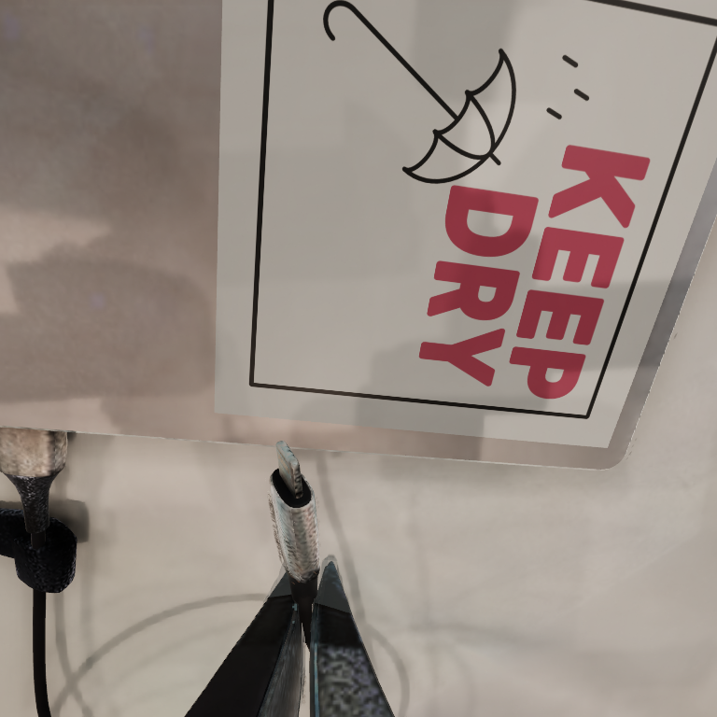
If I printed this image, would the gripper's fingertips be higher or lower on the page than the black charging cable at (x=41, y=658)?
higher
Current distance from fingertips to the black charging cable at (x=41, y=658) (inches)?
roughly 3.7 in
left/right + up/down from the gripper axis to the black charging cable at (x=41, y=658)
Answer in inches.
3.2 in left, then 1.8 in down
